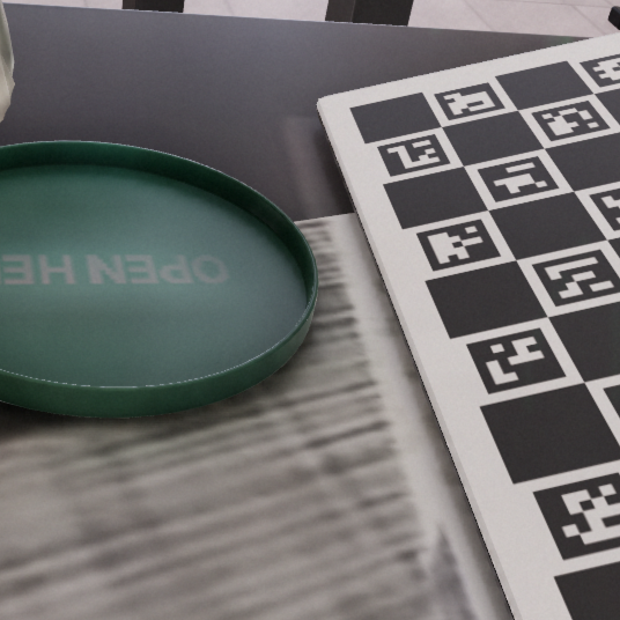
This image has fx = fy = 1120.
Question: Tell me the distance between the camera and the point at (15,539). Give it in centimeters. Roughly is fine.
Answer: 17cm

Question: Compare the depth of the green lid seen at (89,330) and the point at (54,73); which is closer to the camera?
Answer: the green lid seen at (89,330)

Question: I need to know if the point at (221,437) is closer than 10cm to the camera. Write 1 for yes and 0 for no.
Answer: 0

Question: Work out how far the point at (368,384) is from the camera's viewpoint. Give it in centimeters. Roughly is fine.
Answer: 22cm

